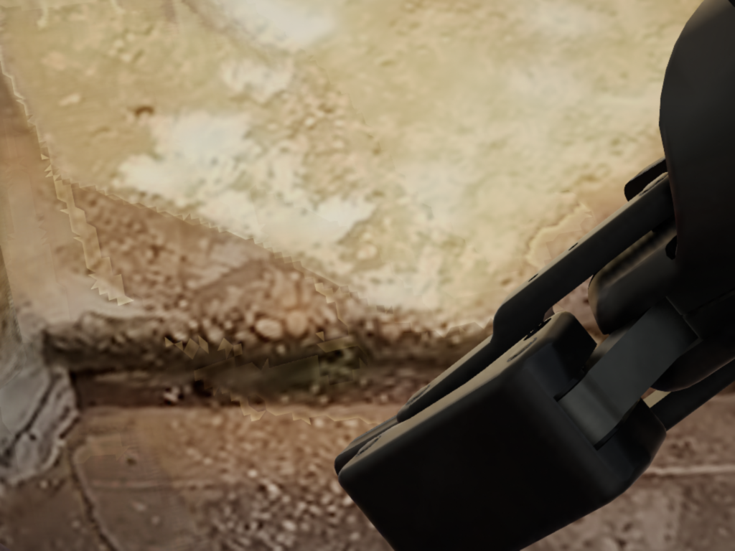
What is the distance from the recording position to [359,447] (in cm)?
54.1

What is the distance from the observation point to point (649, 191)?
19.42 inches

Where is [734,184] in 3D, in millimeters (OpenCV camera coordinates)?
(57, -14, 447)

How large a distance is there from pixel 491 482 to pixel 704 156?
6.4 centimetres

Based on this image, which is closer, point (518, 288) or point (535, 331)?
point (535, 331)

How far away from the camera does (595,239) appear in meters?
0.496

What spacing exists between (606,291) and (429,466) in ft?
0.135

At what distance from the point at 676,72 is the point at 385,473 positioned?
0.273ft

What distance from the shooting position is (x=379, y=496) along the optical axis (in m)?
0.491

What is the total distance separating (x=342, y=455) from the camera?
21.57 inches

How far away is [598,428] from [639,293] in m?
0.027

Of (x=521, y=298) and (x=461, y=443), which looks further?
(x=521, y=298)

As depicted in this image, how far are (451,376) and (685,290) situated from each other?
56 mm

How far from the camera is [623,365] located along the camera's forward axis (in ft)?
1.531

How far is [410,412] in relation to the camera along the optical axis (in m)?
0.509

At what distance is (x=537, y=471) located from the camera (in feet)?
1.519

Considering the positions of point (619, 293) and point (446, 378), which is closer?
point (619, 293)

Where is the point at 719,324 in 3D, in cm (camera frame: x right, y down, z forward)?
(5.7, 0.8, 46.6)

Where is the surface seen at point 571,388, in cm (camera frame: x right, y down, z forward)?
(3.2, 1.8, 45.9)

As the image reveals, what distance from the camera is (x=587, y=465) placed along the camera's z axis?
1.498 ft
